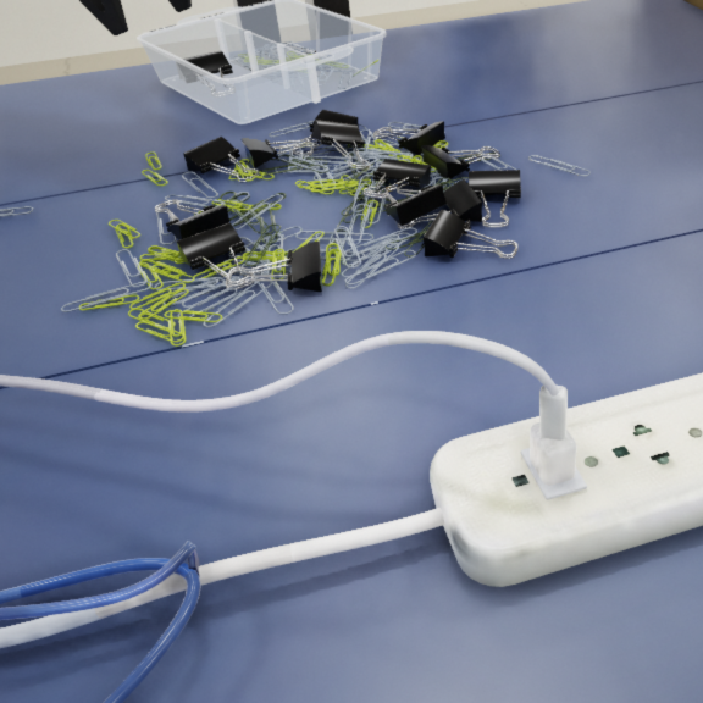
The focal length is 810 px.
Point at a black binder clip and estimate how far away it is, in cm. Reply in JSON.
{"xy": [435, 136], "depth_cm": 56.6}
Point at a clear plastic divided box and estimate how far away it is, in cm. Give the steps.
Pixel: (255, 46)
Edges: (163, 83), (381, 28)
Span in pixels = √((381 − 163)² + (83 − 28)²) = 225 px
Actual span ≈ 18.4 cm
Distance = focal length × actual span / span in pixels = 810 × 18.4 / 225 = 66.2 cm
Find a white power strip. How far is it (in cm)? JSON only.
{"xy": [680, 436], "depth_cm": 30.9}
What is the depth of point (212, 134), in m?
0.601
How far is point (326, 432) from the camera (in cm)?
34.8
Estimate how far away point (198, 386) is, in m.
0.375
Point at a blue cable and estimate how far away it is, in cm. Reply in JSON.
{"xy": [171, 635], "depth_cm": 24.6}
